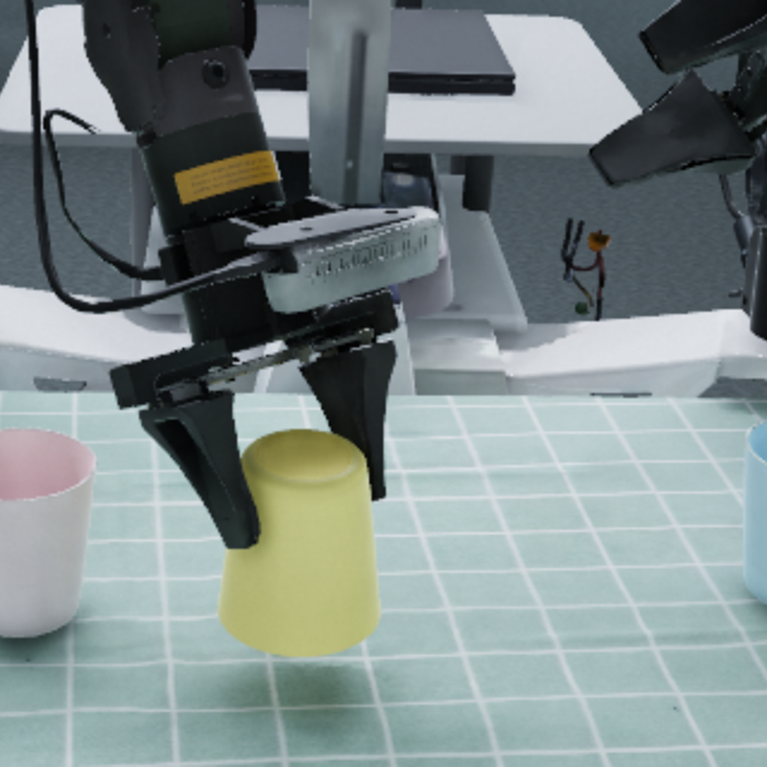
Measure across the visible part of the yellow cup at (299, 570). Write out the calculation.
Real size ≈ 10.2 cm
Edge pixels: (299, 429), (299, 656)
Size in the image = 656 − 429 = 227 px
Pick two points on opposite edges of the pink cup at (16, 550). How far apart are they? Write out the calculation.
Real size ≈ 10.2 cm
Edge pixels: (16, 429), (16, 636)
Size in the image = 636 − 429 = 207 px
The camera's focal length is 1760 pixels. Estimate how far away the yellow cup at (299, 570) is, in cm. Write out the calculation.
Depth = focal length × real size ÷ size in the image = 1760 × 10.2 ÷ 227 = 79.1 cm
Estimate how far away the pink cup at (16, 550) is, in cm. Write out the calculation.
Depth = focal length × real size ÷ size in the image = 1760 × 10.2 ÷ 207 = 86.7 cm
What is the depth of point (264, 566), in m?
0.776
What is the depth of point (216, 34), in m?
0.773
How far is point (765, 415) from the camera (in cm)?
110.1
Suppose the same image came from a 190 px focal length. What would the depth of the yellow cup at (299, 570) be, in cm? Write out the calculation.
Depth = focal length × real size ÷ size in the image = 190 × 10.2 ÷ 227 = 8.5 cm
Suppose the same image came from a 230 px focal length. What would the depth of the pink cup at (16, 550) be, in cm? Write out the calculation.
Depth = focal length × real size ÷ size in the image = 230 × 10.2 ÷ 207 = 11.3 cm
